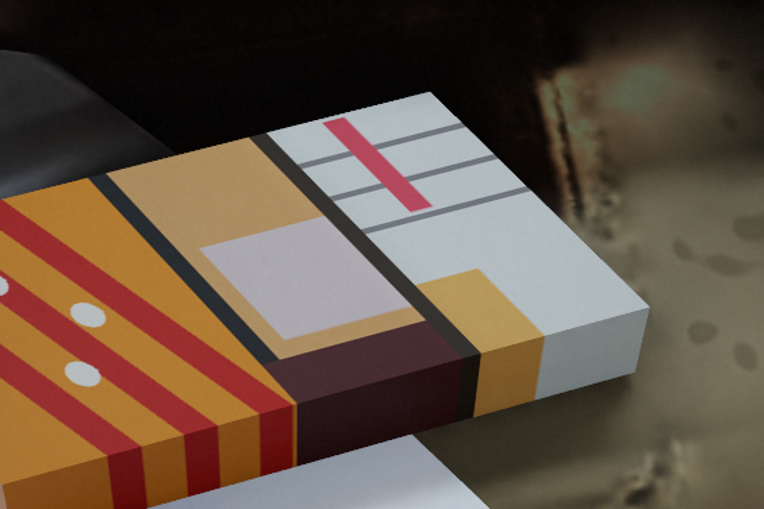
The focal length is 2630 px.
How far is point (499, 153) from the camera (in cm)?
50.9
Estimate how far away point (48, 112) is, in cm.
50.0
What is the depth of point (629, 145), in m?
0.511
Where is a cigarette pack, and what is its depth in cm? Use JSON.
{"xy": [218, 357], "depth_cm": 45.4}
